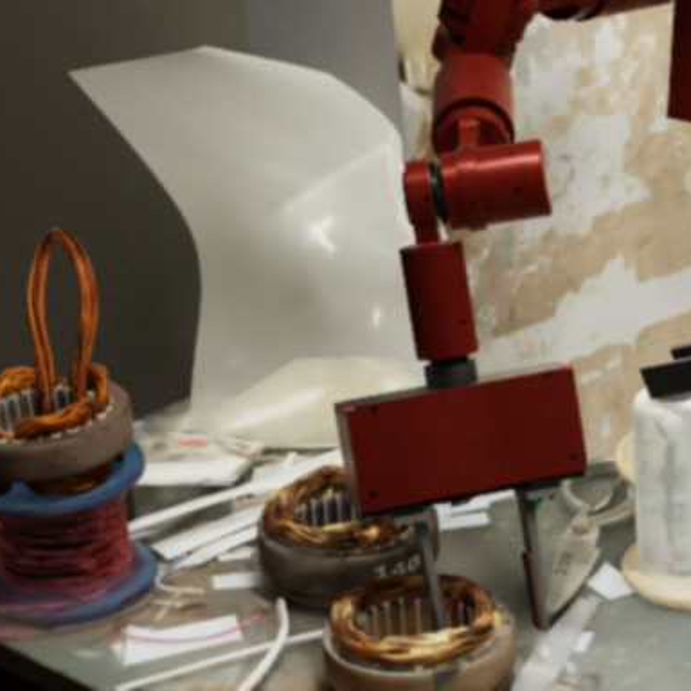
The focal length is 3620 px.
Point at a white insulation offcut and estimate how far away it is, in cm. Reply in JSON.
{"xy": [139, 646], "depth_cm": 264.1}
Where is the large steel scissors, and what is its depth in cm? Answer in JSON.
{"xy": [583, 533], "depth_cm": 271.0}
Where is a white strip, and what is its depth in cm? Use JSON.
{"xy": [186, 506], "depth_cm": 279.0}
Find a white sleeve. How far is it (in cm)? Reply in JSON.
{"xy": [254, 681], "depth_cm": 255.7}
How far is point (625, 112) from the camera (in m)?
3.104
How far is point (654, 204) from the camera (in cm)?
315.4
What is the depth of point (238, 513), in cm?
280.8
